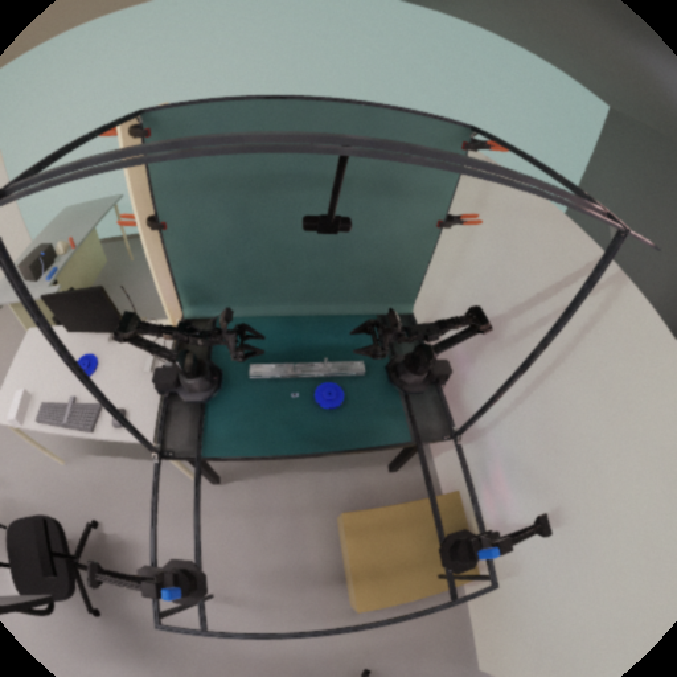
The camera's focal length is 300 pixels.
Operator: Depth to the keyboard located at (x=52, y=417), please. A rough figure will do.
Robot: Approximately 0.93m.
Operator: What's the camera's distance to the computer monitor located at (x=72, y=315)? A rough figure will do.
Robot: Approximately 1.13m.
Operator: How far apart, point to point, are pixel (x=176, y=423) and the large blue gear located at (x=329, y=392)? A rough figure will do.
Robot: Approximately 0.65m.
